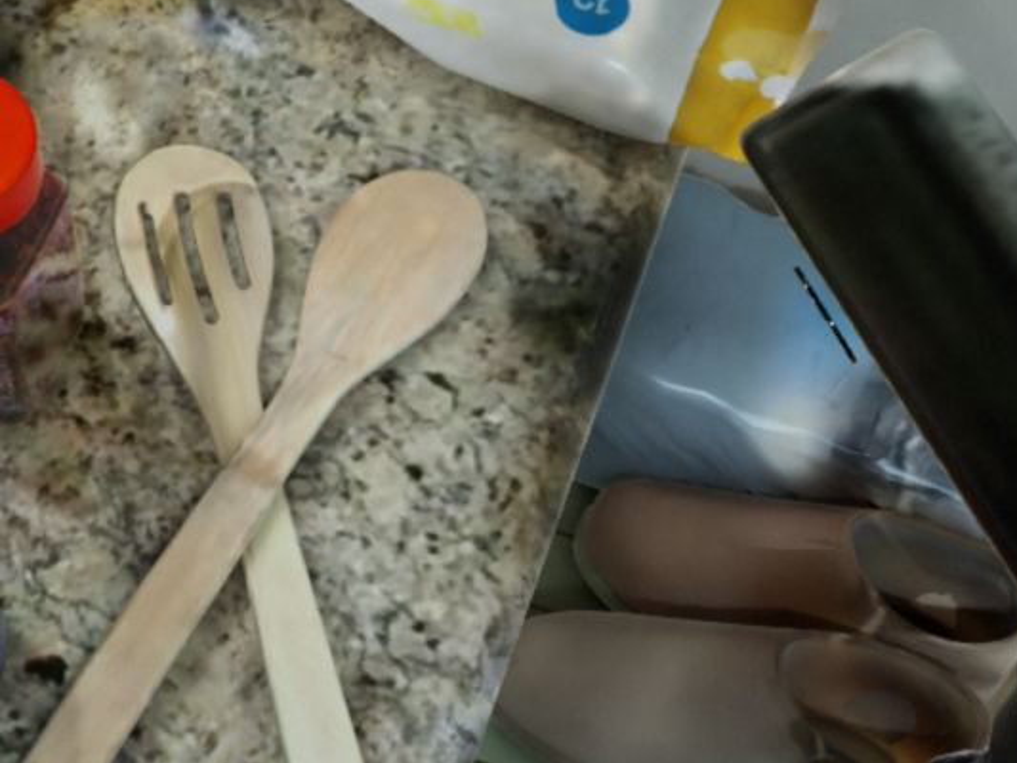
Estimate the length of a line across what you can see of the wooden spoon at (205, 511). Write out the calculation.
Physical size ≈ 27.0 cm
Endpoints: (24, 755), (455, 178)
Apparent size = √((455 − 24)² + (755 − 178)²) = 720 px
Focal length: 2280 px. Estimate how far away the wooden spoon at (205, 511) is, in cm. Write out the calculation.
Depth = focal length × physical size / apparent size = 2280 × 27.0 / 720 = 85.5 cm
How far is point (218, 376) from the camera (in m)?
0.839
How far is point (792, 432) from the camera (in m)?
1.151
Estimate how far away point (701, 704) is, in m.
1.111
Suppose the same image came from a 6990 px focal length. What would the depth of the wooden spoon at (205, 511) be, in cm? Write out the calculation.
Depth = focal length × physical size / apparent size = 6990 × 27.0 / 720 = 262.1 cm
